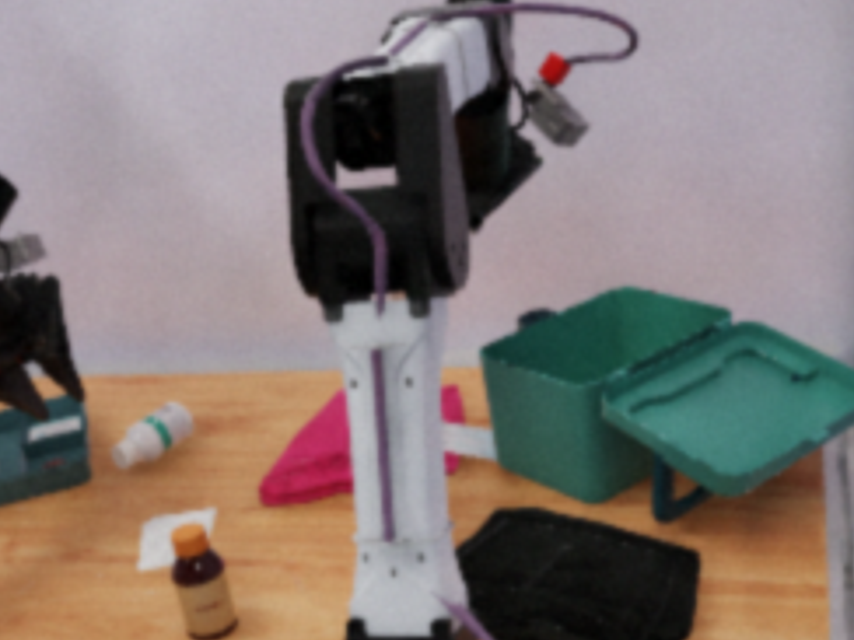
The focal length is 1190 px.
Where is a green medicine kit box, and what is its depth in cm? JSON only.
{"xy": [743, 389], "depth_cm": 108.1}
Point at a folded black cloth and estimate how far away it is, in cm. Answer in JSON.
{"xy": [614, 575], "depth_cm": 96.1}
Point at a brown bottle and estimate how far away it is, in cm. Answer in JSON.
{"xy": [187, 575], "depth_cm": 96.2}
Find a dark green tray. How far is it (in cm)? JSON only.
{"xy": [1, 428], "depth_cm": 145.8}
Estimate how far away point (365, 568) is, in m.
0.691
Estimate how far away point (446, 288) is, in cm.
67.6
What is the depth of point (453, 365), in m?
1.485
